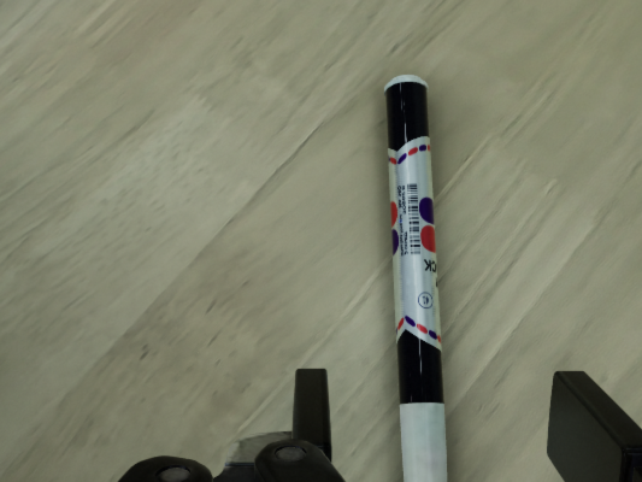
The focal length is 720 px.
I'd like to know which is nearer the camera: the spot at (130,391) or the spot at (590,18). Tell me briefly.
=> The spot at (130,391) sits closer.
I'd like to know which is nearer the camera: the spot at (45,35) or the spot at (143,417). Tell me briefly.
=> The spot at (143,417) sits closer.
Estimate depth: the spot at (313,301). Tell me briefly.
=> 0.253 m from the camera.
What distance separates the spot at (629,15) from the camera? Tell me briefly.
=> Around 0.289 m.
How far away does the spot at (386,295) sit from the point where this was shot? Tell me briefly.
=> I'd estimate 0.254 m.
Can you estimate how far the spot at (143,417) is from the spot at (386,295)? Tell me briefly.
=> It's about 0.092 m.
